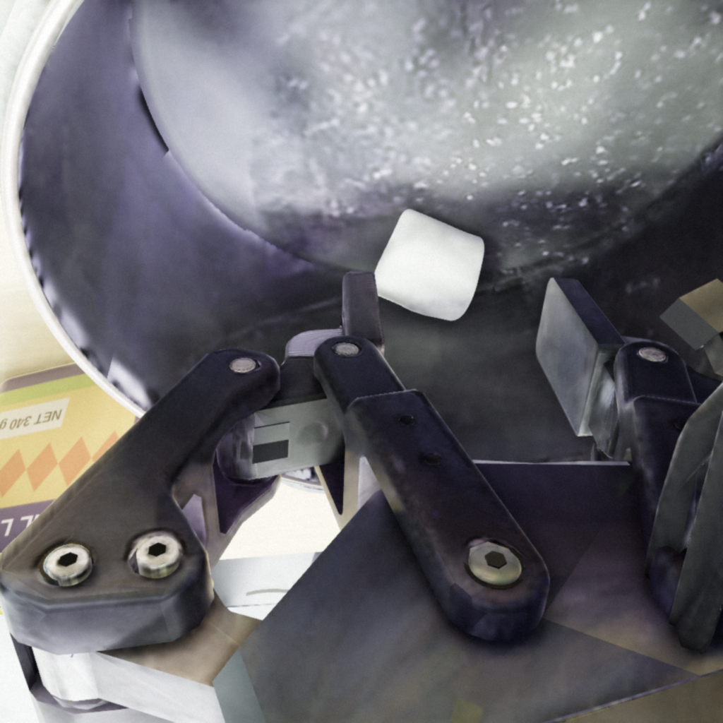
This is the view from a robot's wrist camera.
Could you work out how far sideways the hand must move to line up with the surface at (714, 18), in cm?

Right by 5.8 cm

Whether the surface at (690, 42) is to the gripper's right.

Yes

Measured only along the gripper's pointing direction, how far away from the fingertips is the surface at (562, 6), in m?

0.018 m

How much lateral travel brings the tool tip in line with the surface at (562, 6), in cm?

Right by 2.2 cm

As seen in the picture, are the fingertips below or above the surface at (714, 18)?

Below

